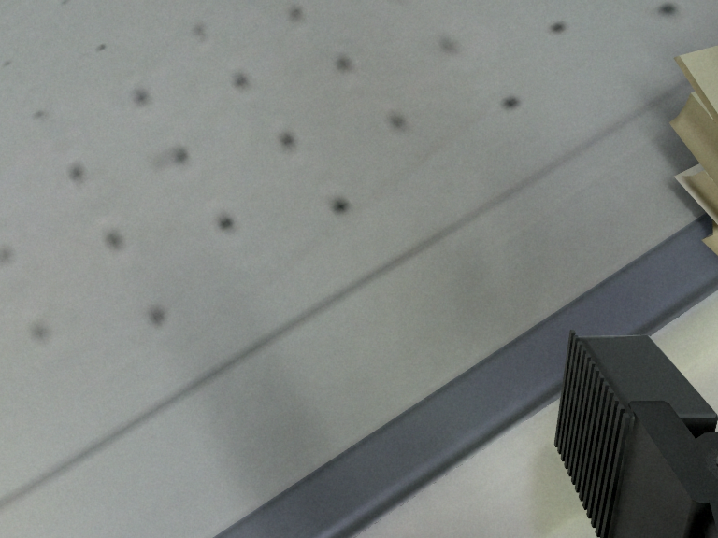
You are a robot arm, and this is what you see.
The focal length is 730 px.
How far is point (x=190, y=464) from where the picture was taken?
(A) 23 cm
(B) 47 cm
(A) 23 cm
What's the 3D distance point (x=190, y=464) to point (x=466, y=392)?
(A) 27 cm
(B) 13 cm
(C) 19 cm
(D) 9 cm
(D) 9 cm
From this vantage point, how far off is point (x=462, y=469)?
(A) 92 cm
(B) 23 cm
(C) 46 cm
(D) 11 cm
(B) 23 cm
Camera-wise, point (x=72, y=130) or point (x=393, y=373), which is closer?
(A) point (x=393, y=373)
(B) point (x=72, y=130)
(A) point (x=393, y=373)
